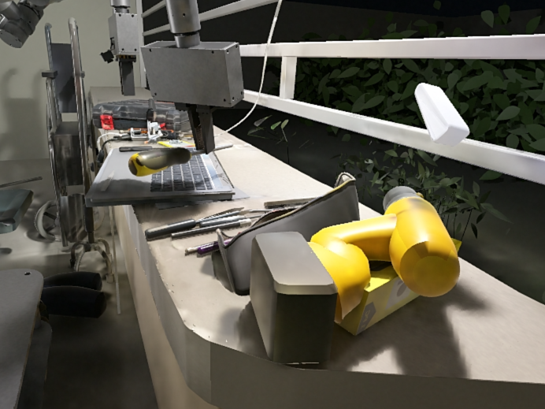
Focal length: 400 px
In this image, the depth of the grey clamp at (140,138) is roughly 1.078 m.
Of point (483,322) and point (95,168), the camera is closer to point (483,322).
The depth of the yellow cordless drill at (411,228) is 0.341 m.
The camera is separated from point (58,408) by 0.888 m.
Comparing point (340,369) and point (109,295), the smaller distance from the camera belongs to point (340,369).
